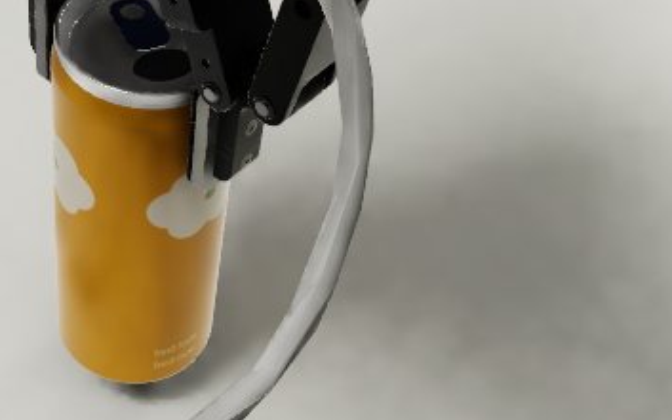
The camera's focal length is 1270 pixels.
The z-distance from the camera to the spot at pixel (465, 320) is 53 cm.
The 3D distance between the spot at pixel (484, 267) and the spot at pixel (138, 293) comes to 18 cm.
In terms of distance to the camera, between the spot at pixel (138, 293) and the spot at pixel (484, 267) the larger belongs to the spot at pixel (484, 267).
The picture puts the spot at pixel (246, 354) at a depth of 50 cm.
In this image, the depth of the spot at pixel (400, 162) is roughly 58 cm.
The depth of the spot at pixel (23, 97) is 57 cm.
